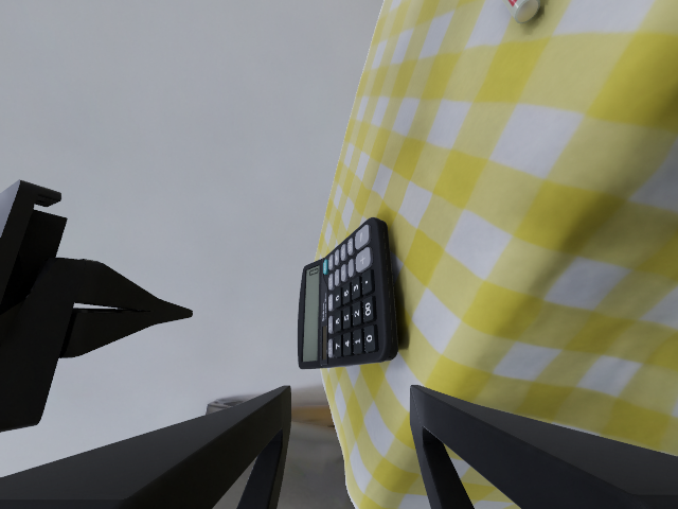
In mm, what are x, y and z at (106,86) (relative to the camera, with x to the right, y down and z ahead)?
(-469, -338, 568)

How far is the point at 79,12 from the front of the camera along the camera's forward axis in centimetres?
51.1

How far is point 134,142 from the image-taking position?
24.55 inches

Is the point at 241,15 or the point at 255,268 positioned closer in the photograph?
the point at 241,15

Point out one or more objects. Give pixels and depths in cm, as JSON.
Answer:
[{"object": "black calculator", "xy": [348, 330], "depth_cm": 24.2}]

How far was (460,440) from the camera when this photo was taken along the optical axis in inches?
2.37

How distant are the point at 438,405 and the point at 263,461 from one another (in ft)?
0.166

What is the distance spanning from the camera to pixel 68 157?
24.04 inches

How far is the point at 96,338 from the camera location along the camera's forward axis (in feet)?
0.445

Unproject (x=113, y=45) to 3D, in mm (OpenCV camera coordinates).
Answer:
(-432, -402, 541)

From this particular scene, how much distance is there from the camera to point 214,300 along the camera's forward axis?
0.862 meters

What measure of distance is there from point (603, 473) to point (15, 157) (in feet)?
3.053

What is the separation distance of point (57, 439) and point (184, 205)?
1023mm

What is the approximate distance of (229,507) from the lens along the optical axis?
0.829 m

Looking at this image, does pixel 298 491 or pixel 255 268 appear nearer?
pixel 255 268

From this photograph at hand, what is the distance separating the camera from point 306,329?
0.309 m

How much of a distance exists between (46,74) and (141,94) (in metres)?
0.158

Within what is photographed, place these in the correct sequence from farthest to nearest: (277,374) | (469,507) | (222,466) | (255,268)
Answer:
(277,374), (255,268), (469,507), (222,466)
